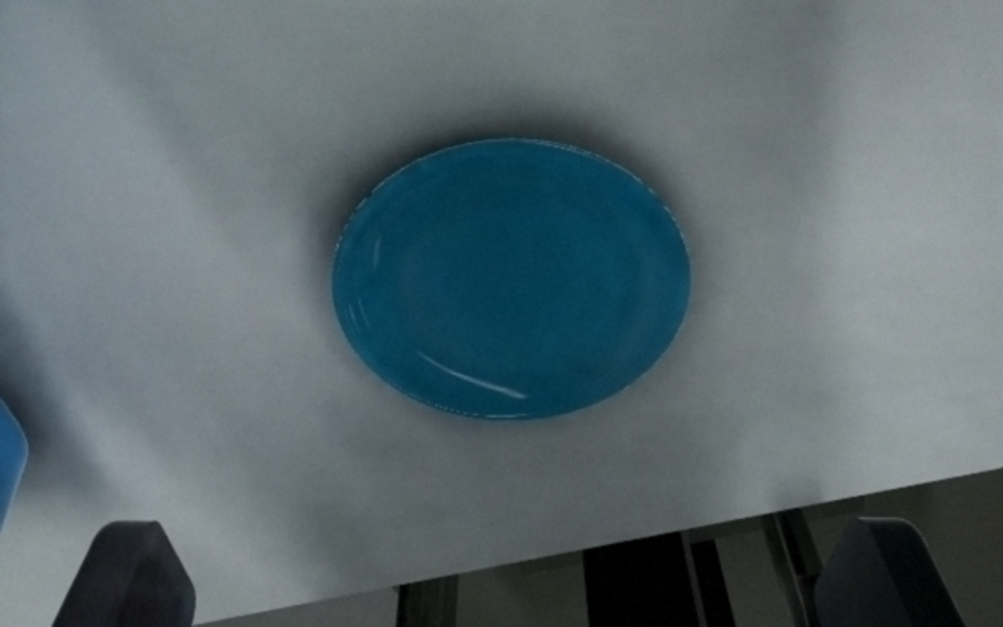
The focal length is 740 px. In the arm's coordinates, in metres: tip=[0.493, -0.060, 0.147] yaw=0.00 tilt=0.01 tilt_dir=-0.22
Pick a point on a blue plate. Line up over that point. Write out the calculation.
Blue plate: pixel (445, 276)
Going straight down, the gripper lands at: (501, 154)
Gap right in the image ≈ -0.015 m
Gap up in the image ≈ -0.041 m
Image right, in the arm's axes = (cos(yaw), sin(yaw)) = (cos(0.00), sin(0.00)) = (1.000, 0.000)
Image up, in the arm's axes = (-sin(yaw), cos(yaw)) = (0.000, 1.000)
Move = gap right × image right + gap up × image up = -0.015 × (1.000, 0.000) + (-0.041) × (0.000, 1.000) = (-0.015, -0.041) m
New position = tip + move = (0.493, -0.060) + (-0.015, -0.041) = (0.478, -0.101) m
Length of the move = √((-0.015)² + (-0.041)²) = 0.044 m
Lined up before the move (within 0.02 m)? 0.044 ≥ 0.02, so no
